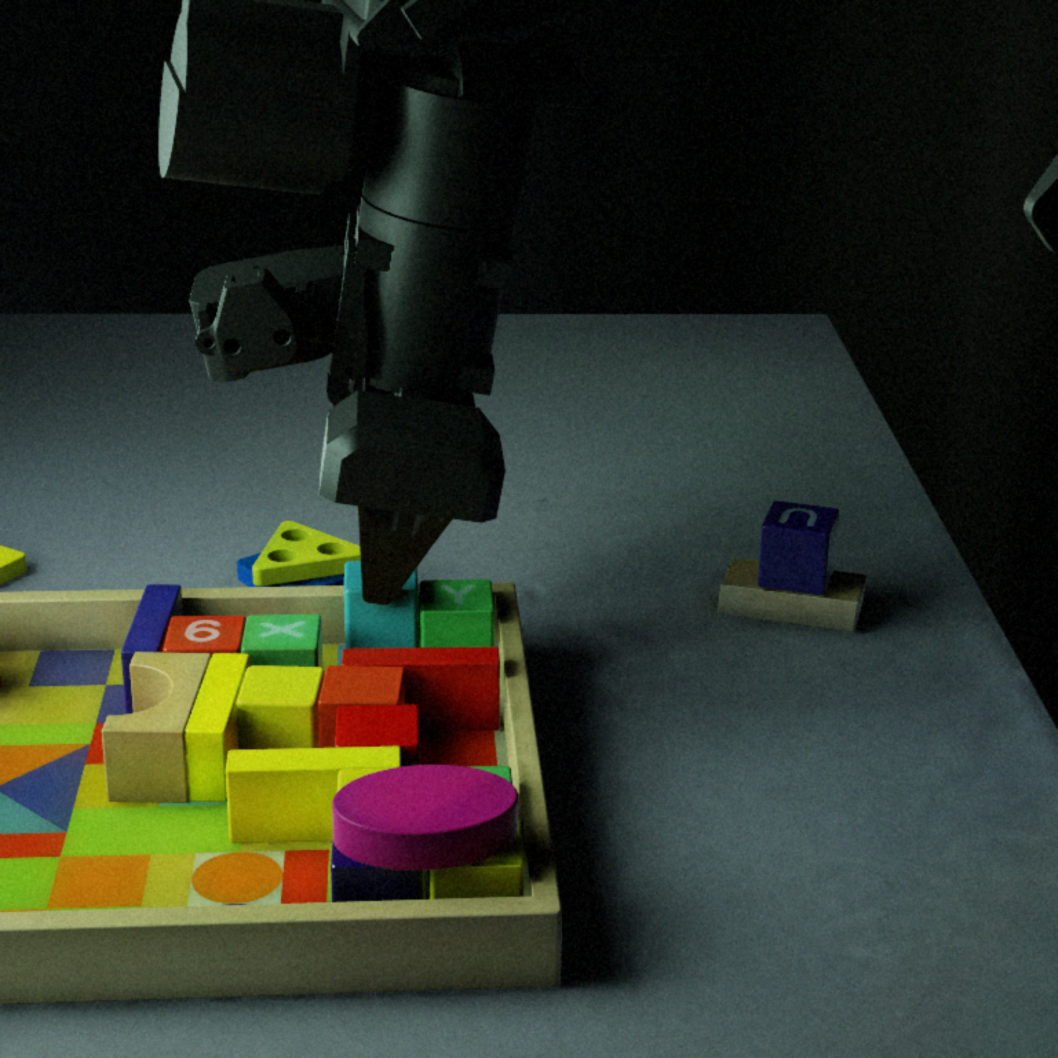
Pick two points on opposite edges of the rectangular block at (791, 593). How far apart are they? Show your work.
True span ≈ 6.1 cm
Edge pixels: (720, 584), (862, 603)
Span in pixels = sqrt((862 - 720)^2 + (603 - 584)^2) = 143 px
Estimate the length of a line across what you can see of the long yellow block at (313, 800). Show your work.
True span ≈ 3.2 cm
Edge pixels: (312, 748), (315, 841)
Span in pixels = sqrt((315 - 312)^2 + (841 - 748)^2) = 93 px
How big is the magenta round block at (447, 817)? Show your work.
True span ≈ 5.8 cm
Edge pixels: (332, 817), (517, 817)
Span in pixels = 517 - 332 = 185 px
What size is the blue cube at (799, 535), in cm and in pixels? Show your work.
True span ≈ 4.0 cm
Edge pixels: (792, 592), (803, 504)
Span in pixels = sqrt((803 - 792)^2 + (592 - 504)^2) = 89 px
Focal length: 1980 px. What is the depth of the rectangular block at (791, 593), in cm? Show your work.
Distance from the camera = focal length * true span / span in pixels = 1980 * 6.1 / 143 = 84.5 cm
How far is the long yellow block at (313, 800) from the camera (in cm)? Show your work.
Distance from the camera = focal length * true span / span in pixels = 1980 * 3.2 / 93 = 68.1 cm
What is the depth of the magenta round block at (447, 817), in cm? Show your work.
Distance from the camera = focal length * true span / span in pixels = 1980 * 5.8 / 185 = 62.1 cm
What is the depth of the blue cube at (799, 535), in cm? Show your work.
Distance from the camera = focal length * true span / span in pixels = 1980 * 4.0 / 89 = 89.0 cm
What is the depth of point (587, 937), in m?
0.643
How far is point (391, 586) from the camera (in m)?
0.767
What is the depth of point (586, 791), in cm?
72.5
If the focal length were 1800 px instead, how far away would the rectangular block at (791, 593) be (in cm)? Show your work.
Distance from the camera = focal length * true span / span in pixels = 1800 * 6.1 / 143 = 76.8 cm
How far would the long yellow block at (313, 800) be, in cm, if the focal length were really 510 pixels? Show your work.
Distance from the camera = focal length * true span / span in pixels = 510 * 3.2 / 93 = 17.5 cm
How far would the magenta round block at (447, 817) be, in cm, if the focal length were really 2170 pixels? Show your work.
Distance from the camera = focal length * true span / span in pixels = 2170 * 5.8 / 185 = 68.0 cm
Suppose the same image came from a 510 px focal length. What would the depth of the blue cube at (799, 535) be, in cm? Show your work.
Distance from the camera = focal length * true span / span in pixels = 510 * 4.0 / 89 = 22.9 cm
